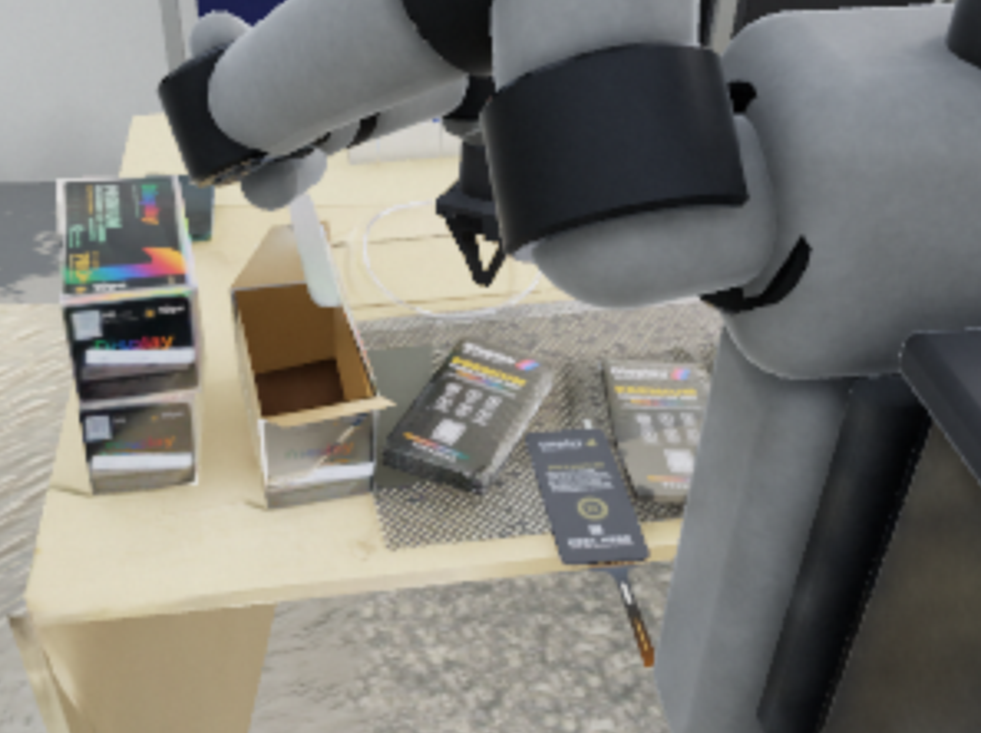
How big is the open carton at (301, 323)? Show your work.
Real size ≈ 26.4 cm
Edge pixels: (280, 224), (340, 498)
Apparent size = sqrt((340 - 280)^2 + (498 - 224)^2) = 280 px
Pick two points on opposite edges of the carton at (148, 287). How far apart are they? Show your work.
Real size ≈ 10.5 cm
Edge pixels: (60, 293), (197, 284)
Apparent size = sqrt((197 - 60)^2 + (293 - 284)^2) = 137 px
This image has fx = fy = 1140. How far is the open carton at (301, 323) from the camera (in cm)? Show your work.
Distance = focal length * real size / apparent size = 1140 * 26.4 / 280 = 107.5 cm
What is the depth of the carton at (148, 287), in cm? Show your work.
Distance = focal length * real size / apparent size = 1140 * 10.5 / 137 = 87.4 cm
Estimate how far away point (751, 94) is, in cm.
44.7
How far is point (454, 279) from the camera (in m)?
1.24
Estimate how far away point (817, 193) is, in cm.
41.7
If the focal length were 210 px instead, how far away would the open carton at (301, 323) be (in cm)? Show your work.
Distance = focal length * real size / apparent size = 210 * 26.4 / 280 = 19.8 cm
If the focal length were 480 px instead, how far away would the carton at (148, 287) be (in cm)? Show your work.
Distance = focal length * real size / apparent size = 480 * 10.5 / 137 = 36.8 cm
